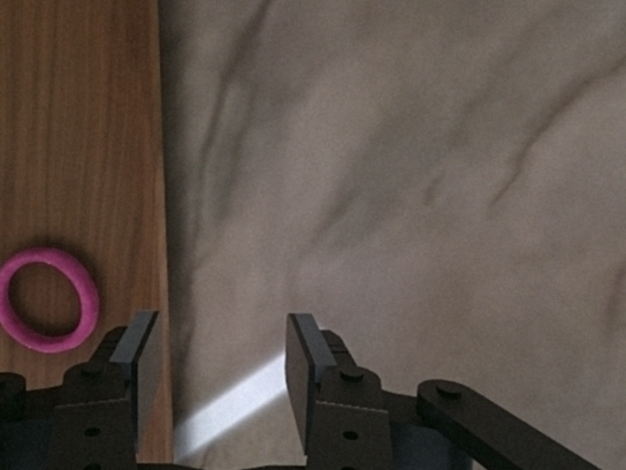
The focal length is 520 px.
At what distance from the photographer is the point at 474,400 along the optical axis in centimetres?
11.0

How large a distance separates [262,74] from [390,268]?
0.078 metres

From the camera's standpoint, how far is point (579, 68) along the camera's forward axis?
16.5 centimetres

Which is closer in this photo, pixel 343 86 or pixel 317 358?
pixel 317 358

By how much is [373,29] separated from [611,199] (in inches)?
3.54

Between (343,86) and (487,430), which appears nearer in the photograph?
(487,430)

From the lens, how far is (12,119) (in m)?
0.169

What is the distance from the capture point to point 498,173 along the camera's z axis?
0.573ft

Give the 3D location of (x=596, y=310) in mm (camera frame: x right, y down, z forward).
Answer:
(89, 23, 187)

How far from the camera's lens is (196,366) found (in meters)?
0.199

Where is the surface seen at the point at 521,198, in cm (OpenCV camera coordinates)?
(6.4, -1.2, 17.7)

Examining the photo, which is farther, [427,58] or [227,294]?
[227,294]

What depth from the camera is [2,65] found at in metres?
0.164

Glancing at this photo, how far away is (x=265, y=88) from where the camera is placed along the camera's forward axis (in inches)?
6.63

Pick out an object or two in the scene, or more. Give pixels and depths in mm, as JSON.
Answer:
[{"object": "pink ring", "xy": [32, 341], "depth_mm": 186}]

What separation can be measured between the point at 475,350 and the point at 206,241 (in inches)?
3.93

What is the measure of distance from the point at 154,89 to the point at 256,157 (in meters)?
0.040

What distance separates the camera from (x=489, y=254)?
0.182 metres
